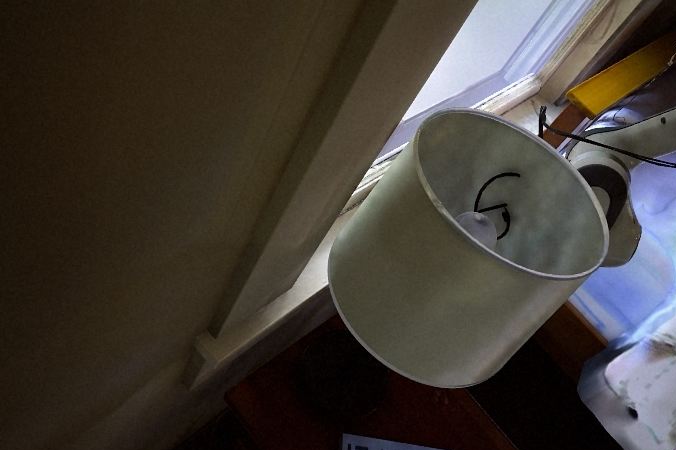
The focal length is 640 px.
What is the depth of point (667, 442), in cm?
124.1
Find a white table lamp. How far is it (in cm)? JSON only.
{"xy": [404, 238], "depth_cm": 68.7}
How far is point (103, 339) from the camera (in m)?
0.588
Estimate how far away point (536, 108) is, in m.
1.492
